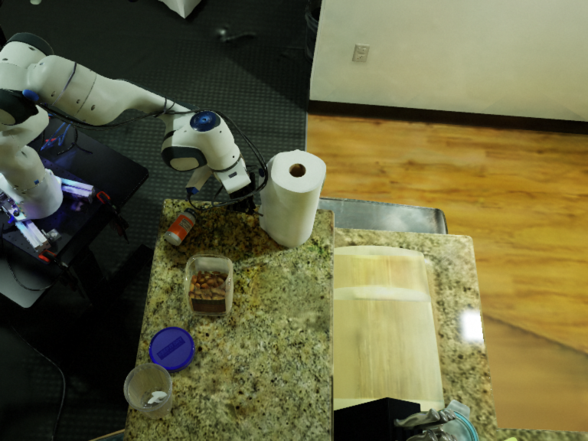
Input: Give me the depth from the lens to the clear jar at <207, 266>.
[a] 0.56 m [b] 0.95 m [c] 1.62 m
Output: c
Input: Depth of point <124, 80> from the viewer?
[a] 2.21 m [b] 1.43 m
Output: b
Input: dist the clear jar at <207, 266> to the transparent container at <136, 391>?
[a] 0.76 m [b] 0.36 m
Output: b
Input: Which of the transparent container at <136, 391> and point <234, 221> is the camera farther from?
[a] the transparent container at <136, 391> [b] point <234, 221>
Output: b
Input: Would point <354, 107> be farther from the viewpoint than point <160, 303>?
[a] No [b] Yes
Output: b
